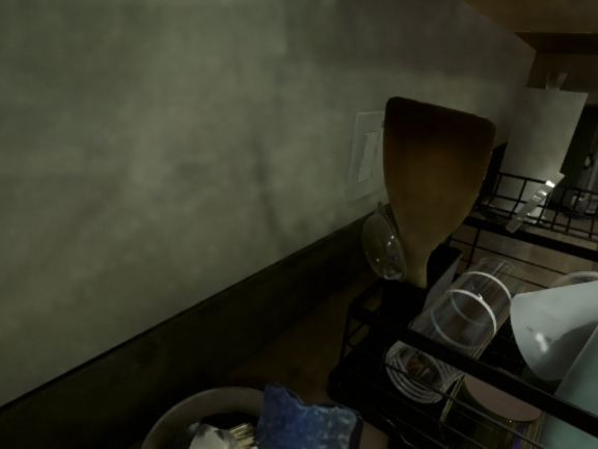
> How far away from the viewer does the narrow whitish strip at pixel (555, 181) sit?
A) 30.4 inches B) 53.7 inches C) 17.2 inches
C)
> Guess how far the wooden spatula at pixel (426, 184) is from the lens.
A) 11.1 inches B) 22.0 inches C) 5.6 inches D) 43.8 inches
A)
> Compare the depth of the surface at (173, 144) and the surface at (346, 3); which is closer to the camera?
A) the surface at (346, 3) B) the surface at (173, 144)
B)
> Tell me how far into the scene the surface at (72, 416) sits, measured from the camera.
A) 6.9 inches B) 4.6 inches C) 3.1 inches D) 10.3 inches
D)
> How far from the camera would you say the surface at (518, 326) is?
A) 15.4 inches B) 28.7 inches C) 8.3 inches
A)
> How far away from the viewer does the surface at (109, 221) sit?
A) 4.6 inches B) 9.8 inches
B)
